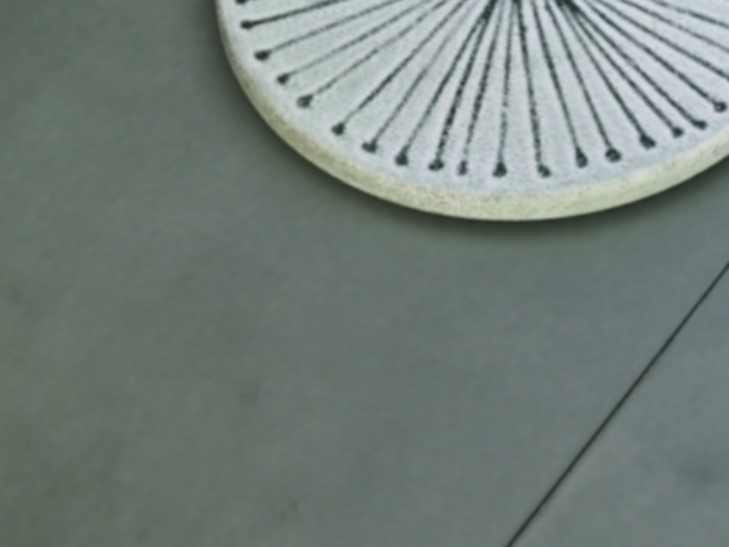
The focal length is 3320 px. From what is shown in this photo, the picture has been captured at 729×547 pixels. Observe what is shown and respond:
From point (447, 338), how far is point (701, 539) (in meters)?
0.05

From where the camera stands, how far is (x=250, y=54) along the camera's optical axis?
1.795 feet

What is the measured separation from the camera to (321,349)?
0.52 meters

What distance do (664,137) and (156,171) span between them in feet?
0.27

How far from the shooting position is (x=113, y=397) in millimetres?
519

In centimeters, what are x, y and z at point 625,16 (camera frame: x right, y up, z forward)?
(4.3, 4.2, 54.5)

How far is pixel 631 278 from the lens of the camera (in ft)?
1.72

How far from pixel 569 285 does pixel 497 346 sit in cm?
1.6

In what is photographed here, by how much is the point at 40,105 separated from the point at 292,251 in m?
0.05

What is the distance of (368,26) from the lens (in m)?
0.55

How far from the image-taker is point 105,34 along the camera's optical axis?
56.3cm

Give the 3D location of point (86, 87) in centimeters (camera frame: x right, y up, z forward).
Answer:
(-4.7, 3.1, 55.6)

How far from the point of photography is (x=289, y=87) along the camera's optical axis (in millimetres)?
542

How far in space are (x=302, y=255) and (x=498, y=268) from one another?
3.2 centimetres

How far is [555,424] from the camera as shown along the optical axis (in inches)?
20.02

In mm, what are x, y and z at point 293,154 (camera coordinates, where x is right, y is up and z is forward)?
(-12, 20, 544)

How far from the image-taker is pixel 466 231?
1.744 ft

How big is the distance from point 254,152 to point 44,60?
42 millimetres
